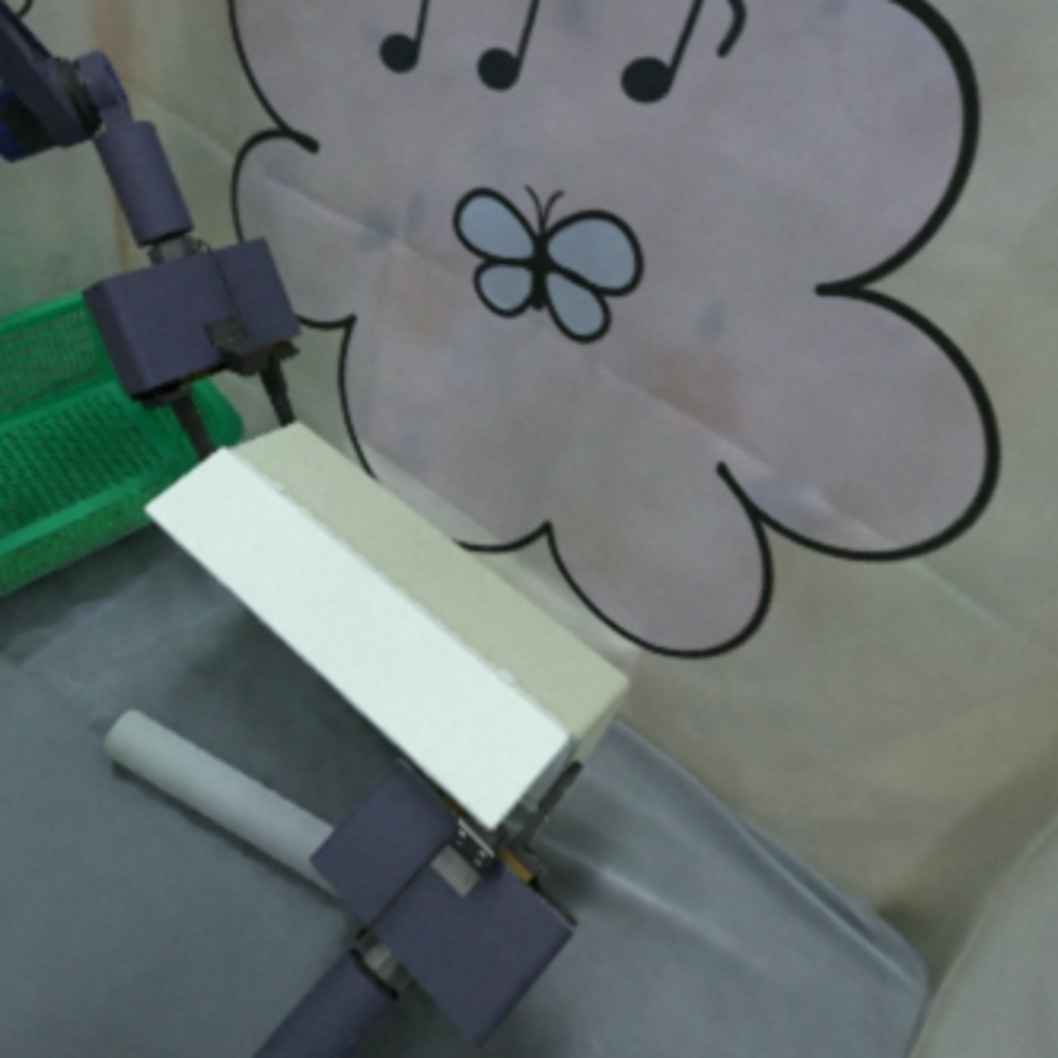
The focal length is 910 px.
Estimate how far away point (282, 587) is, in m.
0.621
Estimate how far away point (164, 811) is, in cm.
72.3
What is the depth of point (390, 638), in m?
0.599
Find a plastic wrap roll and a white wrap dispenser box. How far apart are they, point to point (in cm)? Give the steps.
Plastic wrap roll: pixel (256, 814), depth ≈ 69.2 cm
White wrap dispenser box: pixel (482, 731), depth ≈ 56.4 cm
Difference in the image plane ≈ 19.4 cm
Depth difference = 69.2 - 56.4 = 12.8 cm
Distance = √(difference in the image plane² + depth difference²) = √(19.4² + 12.8²) = 23.2 cm
